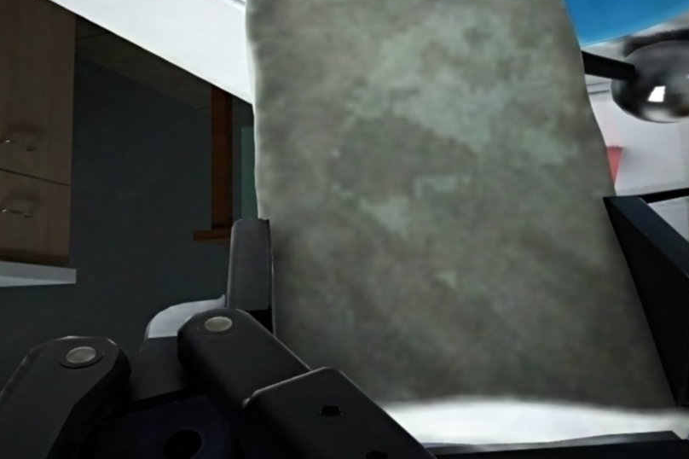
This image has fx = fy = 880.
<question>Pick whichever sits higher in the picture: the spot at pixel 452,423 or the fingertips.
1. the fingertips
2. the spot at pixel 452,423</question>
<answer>1.</answer>
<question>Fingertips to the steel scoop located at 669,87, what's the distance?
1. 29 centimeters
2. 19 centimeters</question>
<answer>1.</answer>
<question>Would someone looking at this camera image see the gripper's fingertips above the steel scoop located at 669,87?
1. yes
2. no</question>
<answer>2.</answer>
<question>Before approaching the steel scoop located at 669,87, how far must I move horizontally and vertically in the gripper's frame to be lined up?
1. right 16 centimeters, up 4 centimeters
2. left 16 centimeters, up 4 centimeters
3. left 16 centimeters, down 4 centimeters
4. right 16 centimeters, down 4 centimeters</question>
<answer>4.</answer>
